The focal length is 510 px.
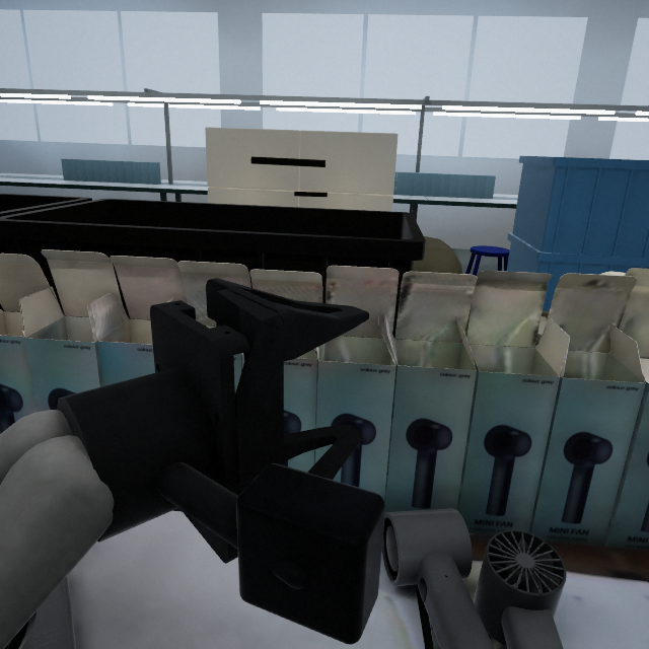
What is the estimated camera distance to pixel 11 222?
2.288 feet

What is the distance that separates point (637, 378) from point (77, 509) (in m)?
0.447

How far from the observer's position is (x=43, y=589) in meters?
0.163

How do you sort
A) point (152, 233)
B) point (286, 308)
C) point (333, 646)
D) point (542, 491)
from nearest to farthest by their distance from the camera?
point (286, 308) → point (333, 646) → point (542, 491) → point (152, 233)

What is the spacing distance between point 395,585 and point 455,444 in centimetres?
13.2

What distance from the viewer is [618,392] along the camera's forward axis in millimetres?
436

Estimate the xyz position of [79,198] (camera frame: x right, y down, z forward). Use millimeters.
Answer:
(-477, -246, 998)

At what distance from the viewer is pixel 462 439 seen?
1.533 feet

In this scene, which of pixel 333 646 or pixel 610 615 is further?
pixel 610 615

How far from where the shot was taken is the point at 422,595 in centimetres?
38.9

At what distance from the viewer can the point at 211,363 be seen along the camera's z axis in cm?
19.2

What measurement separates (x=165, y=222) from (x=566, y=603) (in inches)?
34.69

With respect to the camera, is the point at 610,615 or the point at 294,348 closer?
the point at 294,348

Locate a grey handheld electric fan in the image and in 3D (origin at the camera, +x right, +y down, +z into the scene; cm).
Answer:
(418, 548), at (7.3, 17.5, 40.1)

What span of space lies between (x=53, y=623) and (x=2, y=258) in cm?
33.1

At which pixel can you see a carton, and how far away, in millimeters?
(569,474), 465 millimeters

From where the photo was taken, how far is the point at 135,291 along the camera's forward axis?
519 millimetres

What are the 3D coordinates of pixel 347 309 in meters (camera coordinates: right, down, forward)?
(0.012, -0.008, 0.264)

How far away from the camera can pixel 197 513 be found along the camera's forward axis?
17.4 centimetres
